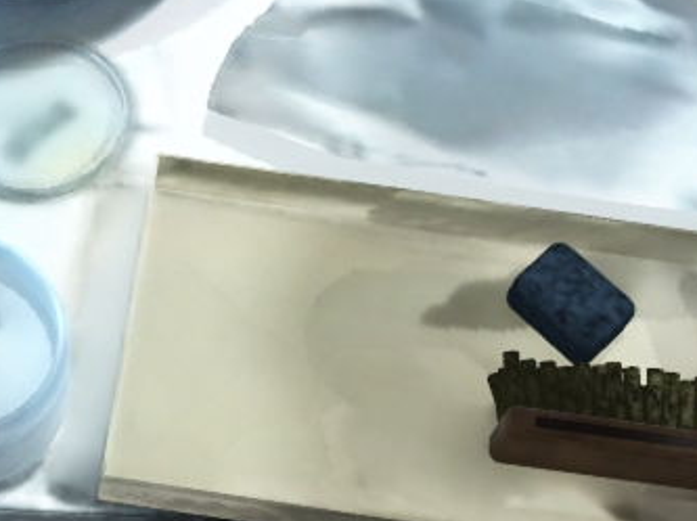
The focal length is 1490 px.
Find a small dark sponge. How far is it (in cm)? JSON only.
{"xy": [566, 279], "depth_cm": 69.3}
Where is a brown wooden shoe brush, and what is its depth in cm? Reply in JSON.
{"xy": [647, 419], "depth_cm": 64.9}
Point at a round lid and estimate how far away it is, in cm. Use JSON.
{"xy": [19, 91], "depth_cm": 76.7}
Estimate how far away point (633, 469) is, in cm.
65.3
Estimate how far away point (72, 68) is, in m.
0.776
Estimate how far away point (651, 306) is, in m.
0.716
